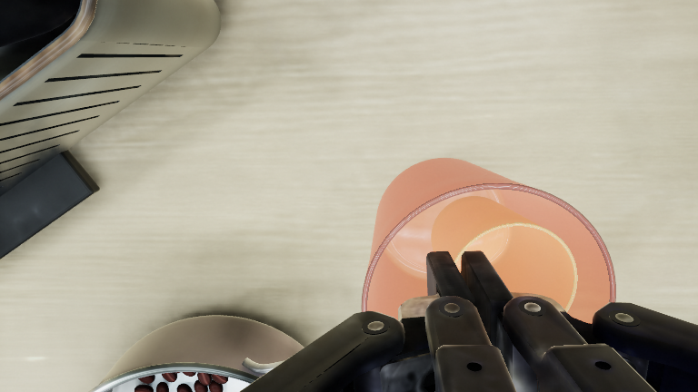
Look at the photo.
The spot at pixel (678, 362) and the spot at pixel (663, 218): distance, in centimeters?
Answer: 15.3 cm
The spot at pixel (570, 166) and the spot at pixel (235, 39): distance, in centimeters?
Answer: 15.1 cm
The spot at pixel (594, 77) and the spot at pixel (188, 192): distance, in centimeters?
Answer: 17.9 cm
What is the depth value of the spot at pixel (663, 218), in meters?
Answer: 0.237 m
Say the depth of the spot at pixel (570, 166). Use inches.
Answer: 9.1 in
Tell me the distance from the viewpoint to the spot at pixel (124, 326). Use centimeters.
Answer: 25.0 cm
